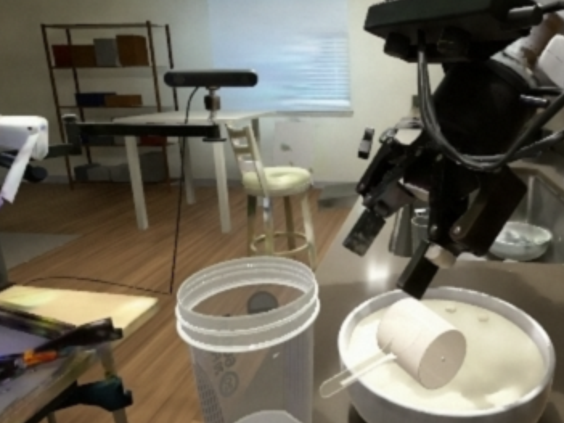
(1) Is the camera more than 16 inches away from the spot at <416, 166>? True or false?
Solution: False.
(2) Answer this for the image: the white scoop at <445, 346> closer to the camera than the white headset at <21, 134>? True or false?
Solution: True.
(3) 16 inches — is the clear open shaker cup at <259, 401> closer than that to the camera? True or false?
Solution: True.
